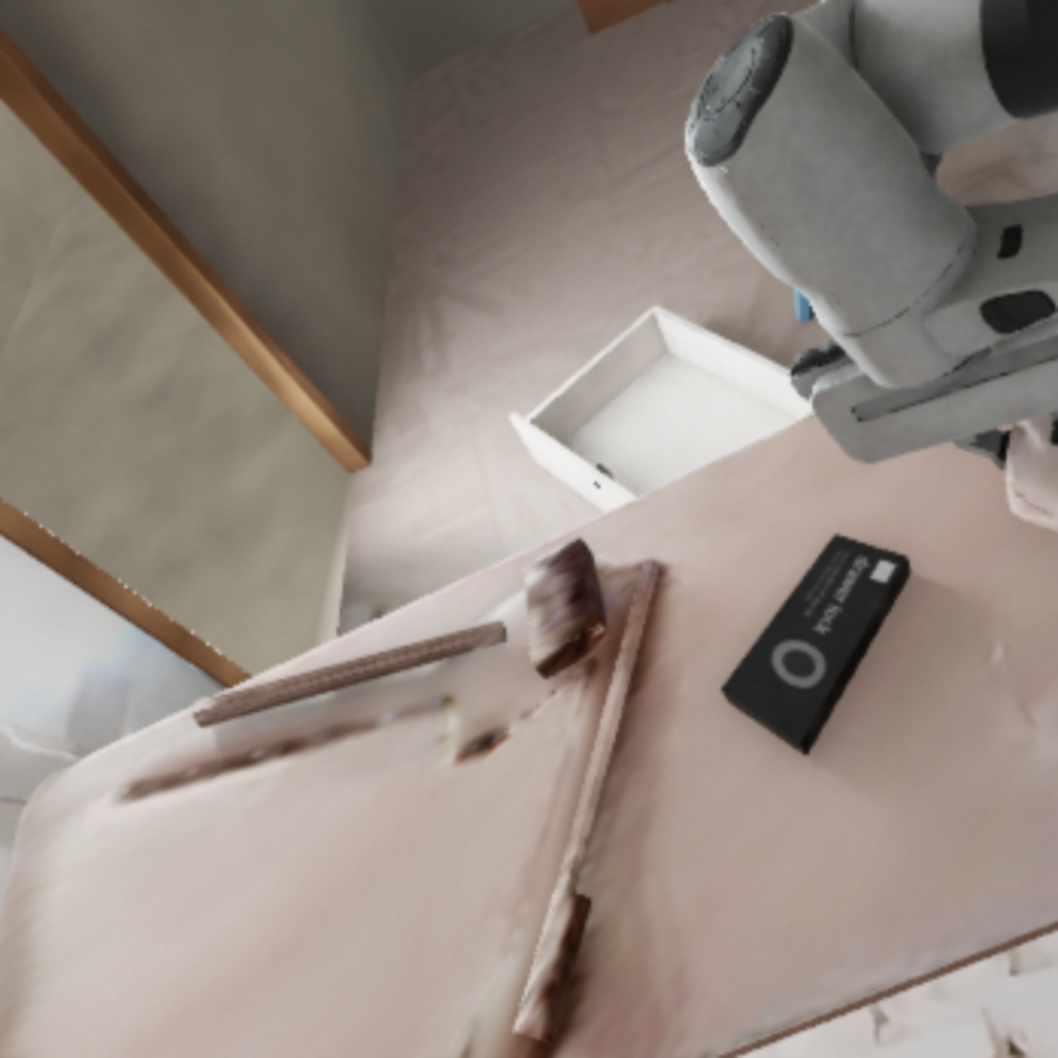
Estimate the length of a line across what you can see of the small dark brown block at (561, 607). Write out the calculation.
Actual span ≈ 5.9 cm
Opposite edges: (527, 616), (602, 598)
Apparent span = sqrt((602 - 527)^2 + (616 - 598)^2) = 77 px
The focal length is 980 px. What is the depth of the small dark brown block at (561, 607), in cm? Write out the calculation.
Depth = focal length * actual span / apparent span = 980 * 5.9 / 77 = 75.1 cm
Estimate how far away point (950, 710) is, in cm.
59.7
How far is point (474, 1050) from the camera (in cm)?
60.0
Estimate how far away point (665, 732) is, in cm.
66.6
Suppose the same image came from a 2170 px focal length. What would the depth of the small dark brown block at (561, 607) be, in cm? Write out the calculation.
Depth = focal length * actual span / apparent span = 2170 * 5.9 / 77 = 166.3 cm
